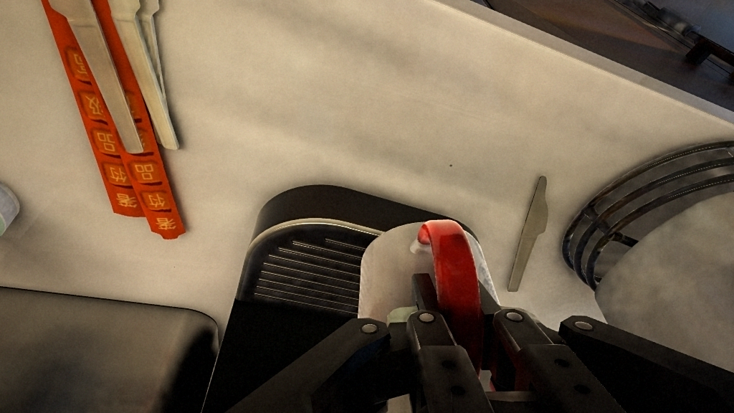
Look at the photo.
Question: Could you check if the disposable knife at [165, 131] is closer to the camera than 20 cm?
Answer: no

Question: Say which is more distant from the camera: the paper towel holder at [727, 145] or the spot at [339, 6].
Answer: the paper towel holder at [727, 145]

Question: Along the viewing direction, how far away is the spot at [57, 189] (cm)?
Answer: 28.8 cm

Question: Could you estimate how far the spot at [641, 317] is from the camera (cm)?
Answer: 25.0 cm

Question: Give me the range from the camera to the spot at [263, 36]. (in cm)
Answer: 21.0 cm

